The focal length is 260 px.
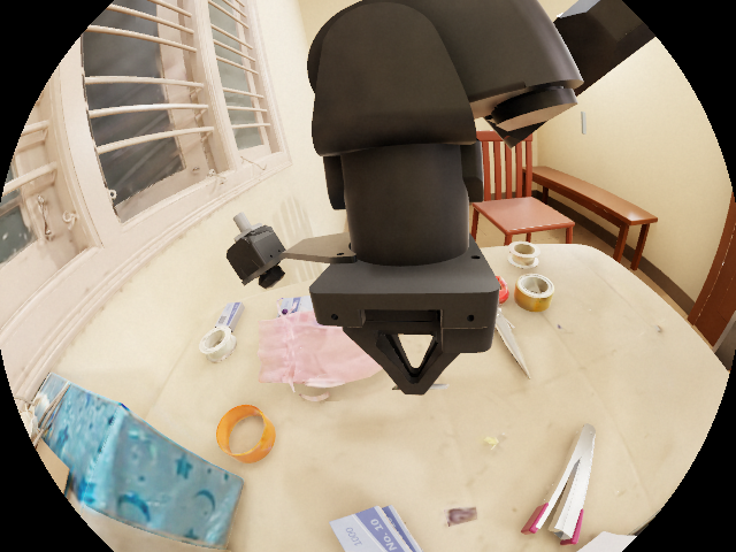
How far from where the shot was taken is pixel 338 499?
0.471 ft

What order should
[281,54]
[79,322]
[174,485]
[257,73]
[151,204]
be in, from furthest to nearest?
1. [281,54]
2. [257,73]
3. [151,204]
4. [79,322]
5. [174,485]

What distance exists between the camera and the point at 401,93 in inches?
2.59

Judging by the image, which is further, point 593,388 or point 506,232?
point 506,232

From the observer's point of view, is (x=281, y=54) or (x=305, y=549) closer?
(x=305, y=549)

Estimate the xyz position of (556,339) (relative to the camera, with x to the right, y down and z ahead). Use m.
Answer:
(0.204, 0.069, 0.223)

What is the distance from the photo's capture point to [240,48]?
672 mm

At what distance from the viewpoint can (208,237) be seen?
0.47 meters

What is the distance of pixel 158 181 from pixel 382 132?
0.72m

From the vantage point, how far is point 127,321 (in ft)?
0.80

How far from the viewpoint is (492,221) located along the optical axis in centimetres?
120.4

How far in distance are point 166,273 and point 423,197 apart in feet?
1.44

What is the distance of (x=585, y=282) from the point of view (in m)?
0.28

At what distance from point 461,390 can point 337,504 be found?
0.476ft

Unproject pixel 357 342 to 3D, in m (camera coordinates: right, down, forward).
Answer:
(-0.006, 0.033, 0.128)

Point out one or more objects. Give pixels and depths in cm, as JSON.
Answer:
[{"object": "yellow tape roll", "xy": [543, 299], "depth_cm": 25.1}, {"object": "red handled scissors", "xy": [503, 298], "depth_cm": 28.3}, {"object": "white spool", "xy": [212, 354], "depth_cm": 29.0}, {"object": "orange ring", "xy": [232, 420], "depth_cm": 20.6}]

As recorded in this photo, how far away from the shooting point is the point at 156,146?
45.3 cm

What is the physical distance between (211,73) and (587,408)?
94.3 centimetres
